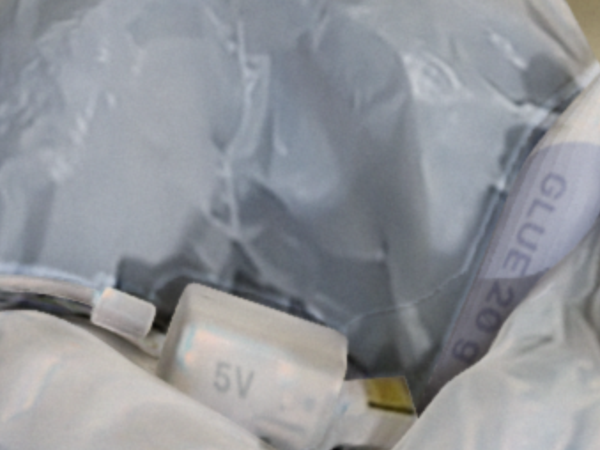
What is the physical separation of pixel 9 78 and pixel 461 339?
119 mm

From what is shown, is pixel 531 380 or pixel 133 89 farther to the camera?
pixel 133 89

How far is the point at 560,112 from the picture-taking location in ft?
1.284

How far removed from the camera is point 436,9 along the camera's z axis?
38.7 centimetres

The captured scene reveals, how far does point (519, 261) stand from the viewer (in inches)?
14.87

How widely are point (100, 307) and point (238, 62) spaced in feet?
0.225

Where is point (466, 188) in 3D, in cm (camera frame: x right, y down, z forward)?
(3.9, -0.9, 39.0)

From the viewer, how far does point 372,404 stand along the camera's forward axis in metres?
0.377

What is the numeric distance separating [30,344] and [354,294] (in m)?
0.098

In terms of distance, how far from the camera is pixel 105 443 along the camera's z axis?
0.319 metres

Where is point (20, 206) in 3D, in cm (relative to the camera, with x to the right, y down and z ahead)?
(-6.3, -0.4, 38.1)

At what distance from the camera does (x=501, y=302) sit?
1.242 feet

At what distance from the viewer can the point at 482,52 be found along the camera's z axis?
388 millimetres

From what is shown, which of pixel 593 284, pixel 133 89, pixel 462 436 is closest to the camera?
pixel 462 436

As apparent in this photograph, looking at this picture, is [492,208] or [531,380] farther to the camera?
[492,208]

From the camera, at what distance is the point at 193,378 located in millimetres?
366

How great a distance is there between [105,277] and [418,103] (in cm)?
8.4
